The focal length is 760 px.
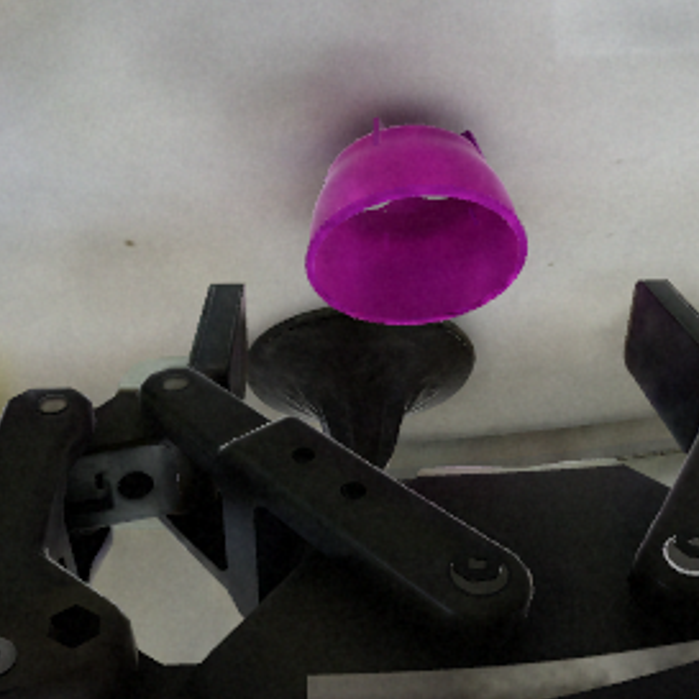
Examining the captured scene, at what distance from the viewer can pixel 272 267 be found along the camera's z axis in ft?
0.844

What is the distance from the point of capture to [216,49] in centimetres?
17.7

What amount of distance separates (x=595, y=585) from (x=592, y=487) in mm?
20

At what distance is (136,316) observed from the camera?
280 millimetres

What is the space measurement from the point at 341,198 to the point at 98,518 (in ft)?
0.339

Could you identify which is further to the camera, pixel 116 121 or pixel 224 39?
pixel 116 121

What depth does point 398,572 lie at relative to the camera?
7.8 centimetres

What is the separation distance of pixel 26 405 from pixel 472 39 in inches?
5.42

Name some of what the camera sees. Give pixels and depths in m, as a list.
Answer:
- purple container (382, 262): 0.232 m

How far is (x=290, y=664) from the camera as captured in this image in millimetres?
73

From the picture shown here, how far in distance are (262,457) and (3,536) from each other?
33 mm

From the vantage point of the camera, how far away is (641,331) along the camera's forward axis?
0.158 metres

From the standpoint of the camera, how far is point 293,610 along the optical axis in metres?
0.080

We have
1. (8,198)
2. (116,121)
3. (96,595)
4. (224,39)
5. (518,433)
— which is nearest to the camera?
(96,595)

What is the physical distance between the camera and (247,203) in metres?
0.228

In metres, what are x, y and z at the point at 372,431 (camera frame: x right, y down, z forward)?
(0.009, 0.031, 0.290)

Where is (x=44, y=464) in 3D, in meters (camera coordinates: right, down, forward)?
(-0.040, 0.016, 0.096)

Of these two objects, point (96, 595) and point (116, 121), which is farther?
point (116, 121)
